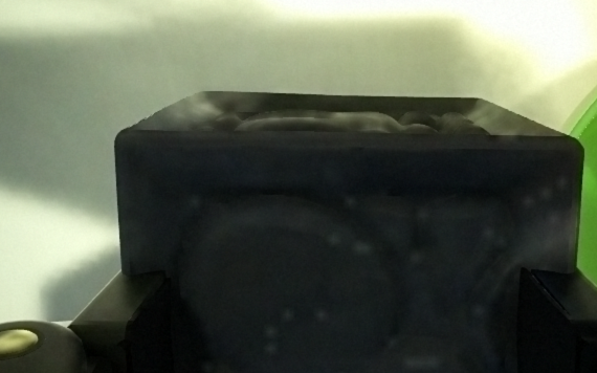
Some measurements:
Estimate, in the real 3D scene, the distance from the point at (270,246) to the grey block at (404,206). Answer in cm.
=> around 1.7 centimetres
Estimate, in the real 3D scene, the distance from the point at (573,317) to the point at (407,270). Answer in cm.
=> around 2.2 centimetres
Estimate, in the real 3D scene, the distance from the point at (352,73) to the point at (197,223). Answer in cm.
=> around 15.6 centimetres
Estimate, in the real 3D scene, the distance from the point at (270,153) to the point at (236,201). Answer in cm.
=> around 0.9 centimetres
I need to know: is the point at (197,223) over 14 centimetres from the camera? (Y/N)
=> N
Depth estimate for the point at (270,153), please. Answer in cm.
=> around 8.4 centimetres
